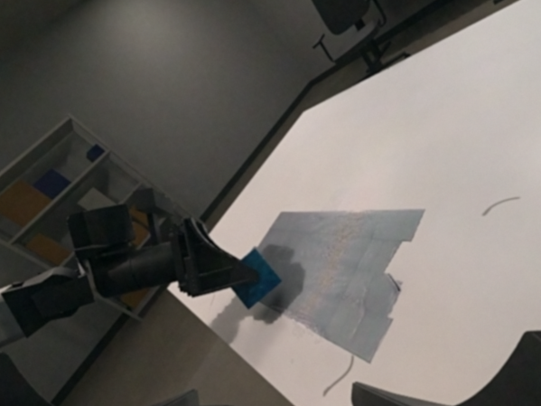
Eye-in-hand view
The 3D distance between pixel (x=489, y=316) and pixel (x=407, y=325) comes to 6.6 centimeters.
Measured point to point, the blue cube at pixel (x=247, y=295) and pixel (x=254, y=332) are 7.1 centimeters apart.
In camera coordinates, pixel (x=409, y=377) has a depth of 22.4 centimeters.
